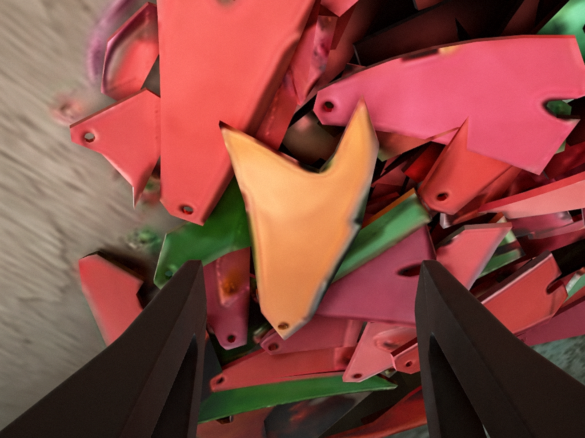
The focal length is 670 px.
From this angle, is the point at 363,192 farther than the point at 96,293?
No

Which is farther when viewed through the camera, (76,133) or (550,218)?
(550,218)

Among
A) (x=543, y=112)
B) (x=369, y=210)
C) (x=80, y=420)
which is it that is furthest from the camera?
(x=369, y=210)

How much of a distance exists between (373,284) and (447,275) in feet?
0.208

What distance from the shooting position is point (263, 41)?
14.5cm

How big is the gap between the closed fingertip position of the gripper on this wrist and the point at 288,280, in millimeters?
46

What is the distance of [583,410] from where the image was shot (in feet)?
0.265

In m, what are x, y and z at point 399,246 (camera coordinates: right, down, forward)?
(0.028, 0.007, 0.175)

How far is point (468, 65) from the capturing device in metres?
0.142

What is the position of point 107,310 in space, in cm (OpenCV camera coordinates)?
(-5.3, 2.6, 19.2)

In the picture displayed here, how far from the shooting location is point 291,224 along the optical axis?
16.8cm

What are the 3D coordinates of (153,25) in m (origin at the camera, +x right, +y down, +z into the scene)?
(-0.031, -0.043, 0.149)

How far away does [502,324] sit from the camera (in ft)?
0.338

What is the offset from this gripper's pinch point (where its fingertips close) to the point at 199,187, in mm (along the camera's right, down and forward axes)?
(-27, -21, 28)

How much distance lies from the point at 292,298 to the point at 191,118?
0.197 ft

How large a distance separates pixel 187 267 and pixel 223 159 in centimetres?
4.0

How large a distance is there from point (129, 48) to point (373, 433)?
151mm

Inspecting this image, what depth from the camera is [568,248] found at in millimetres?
220

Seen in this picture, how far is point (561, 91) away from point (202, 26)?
77mm

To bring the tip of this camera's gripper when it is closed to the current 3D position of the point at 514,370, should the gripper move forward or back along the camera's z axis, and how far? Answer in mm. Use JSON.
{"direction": "back", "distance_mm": 45}

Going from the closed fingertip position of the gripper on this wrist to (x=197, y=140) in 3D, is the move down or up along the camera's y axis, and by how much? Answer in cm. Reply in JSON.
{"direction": "up", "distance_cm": 3.2}

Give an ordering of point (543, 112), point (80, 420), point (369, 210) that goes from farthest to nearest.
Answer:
point (369, 210) → point (543, 112) → point (80, 420)

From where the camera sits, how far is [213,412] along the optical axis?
0.716 ft

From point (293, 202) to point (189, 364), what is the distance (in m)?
0.054

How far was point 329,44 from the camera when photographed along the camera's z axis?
15.4 centimetres

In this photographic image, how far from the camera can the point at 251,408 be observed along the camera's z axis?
0.222 m

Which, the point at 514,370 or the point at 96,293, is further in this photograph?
the point at 96,293
